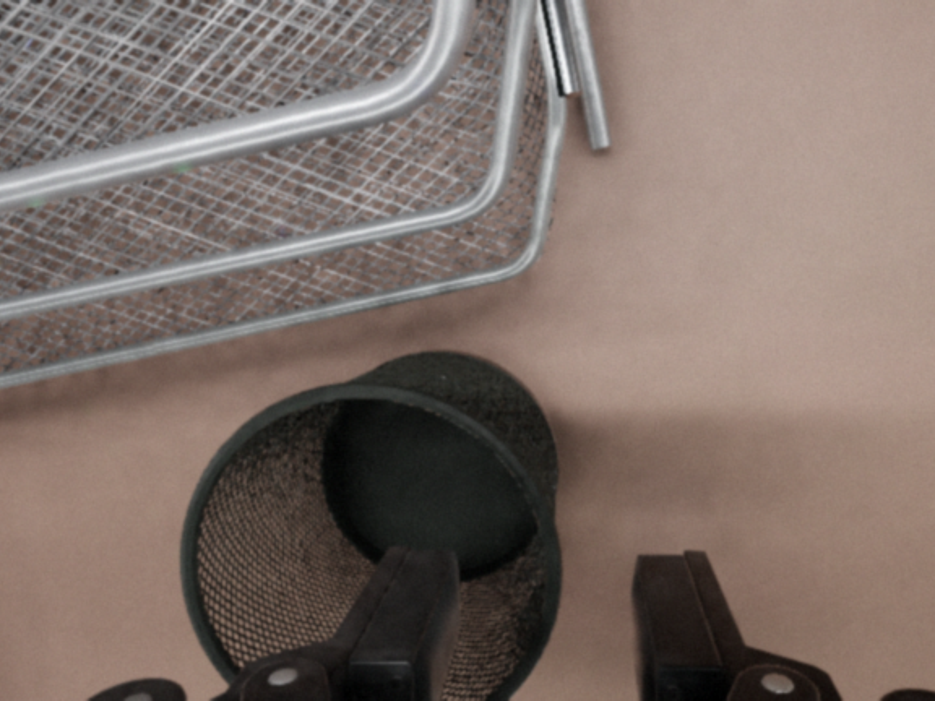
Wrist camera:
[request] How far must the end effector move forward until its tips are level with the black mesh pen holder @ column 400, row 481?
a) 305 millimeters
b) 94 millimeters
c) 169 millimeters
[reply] b
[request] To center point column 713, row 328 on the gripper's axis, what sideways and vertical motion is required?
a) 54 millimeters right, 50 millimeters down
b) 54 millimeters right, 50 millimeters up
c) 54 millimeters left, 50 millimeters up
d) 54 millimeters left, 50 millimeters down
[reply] b
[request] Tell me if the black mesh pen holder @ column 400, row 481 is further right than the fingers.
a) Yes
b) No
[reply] b
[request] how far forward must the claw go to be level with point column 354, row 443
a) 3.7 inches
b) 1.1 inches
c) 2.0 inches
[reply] a
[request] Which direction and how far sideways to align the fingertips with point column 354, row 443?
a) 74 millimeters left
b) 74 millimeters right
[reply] a
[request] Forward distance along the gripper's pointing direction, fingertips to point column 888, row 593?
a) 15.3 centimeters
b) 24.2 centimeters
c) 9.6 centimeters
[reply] c
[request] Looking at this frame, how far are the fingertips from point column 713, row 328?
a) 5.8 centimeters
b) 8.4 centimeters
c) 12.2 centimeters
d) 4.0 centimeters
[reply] c
